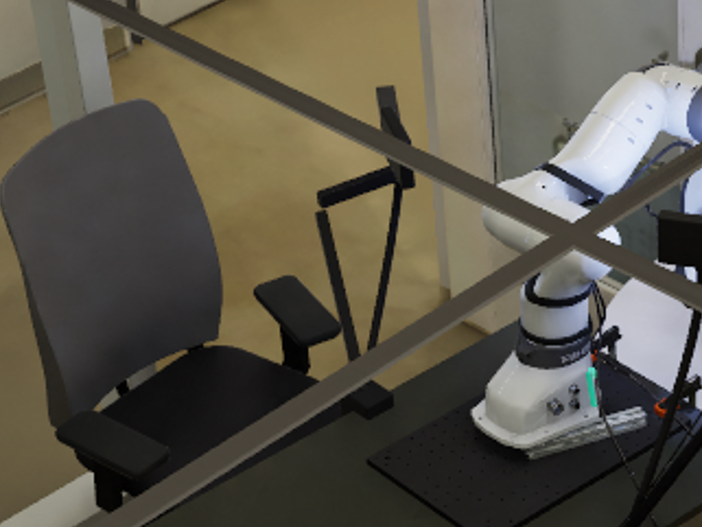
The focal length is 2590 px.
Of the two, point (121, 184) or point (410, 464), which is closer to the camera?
point (410, 464)

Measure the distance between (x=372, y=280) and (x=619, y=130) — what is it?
2325 millimetres

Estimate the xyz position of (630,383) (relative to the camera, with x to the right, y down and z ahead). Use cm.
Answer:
(47.8, 20.5, 441.6)

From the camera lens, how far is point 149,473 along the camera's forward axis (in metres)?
4.827

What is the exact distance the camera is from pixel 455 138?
5935 millimetres

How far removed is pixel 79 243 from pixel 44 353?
0.739 feet

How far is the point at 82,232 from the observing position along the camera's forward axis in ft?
16.587

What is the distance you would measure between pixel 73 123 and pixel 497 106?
118.0 centimetres

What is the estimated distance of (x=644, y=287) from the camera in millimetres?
5008

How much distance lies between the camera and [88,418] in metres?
4.958

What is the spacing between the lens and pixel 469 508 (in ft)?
13.698

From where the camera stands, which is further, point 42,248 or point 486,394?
point 42,248

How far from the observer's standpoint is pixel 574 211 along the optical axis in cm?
409.5

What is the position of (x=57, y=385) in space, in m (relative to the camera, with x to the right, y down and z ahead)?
(-0.570, 0.238, 5.041)

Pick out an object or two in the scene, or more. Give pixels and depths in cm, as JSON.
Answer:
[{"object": "office chair", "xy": [127, 252], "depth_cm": 514.4}]

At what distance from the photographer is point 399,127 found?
434.9 cm

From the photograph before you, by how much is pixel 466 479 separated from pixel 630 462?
0.273 metres
